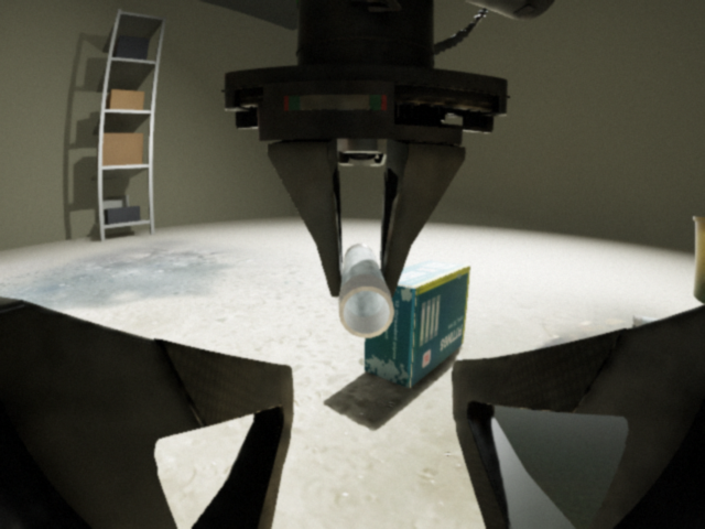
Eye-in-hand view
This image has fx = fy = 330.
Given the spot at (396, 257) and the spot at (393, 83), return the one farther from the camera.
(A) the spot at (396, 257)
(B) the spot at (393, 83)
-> A
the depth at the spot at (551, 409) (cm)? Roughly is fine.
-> 4 centimetres.
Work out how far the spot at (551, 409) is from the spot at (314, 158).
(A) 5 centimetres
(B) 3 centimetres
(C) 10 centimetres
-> C
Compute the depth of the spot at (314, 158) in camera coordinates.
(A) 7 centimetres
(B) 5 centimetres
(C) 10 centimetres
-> C
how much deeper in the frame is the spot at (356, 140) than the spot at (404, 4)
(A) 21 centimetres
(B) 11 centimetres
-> B
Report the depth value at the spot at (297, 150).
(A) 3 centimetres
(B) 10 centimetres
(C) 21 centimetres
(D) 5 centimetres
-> B
